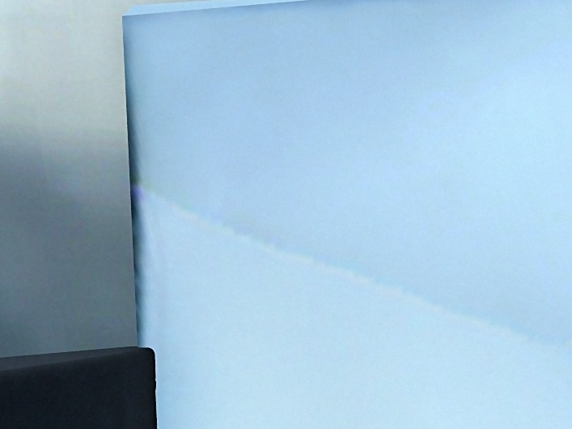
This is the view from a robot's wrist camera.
**Please report the distance between the lens and the spot at pixel [421, 29]. Answer in a sentence.**
The spot at pixel [421, 29] is at a depth of 76 millimetres.

**Find the distance between the spot at pixel [253, 332] and the camera. Answer in a sentence.**
The distance from the camera to the spot at pixel [253, 332] comes out to 82 millimetres.

**depth of the spot at pixel [476, 328]
Answer in a sentence.**
The camera is separated from the spot at pixel [476, 328] by 81 millimetres.

